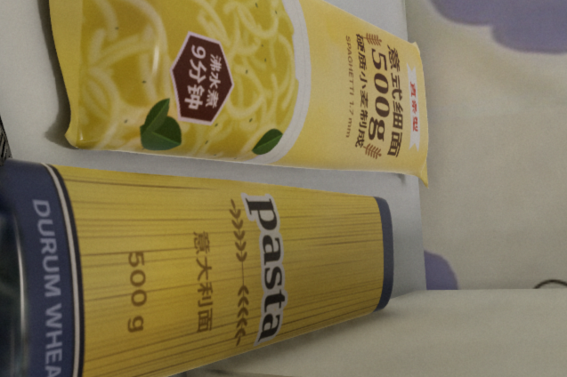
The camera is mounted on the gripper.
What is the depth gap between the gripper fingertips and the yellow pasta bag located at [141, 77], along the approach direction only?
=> That'd be 2.3 centimeters.
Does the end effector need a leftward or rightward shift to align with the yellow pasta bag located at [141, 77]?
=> Right!
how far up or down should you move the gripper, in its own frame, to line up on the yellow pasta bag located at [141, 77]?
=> It's 7.7 centimeters up in the gripper's frame.
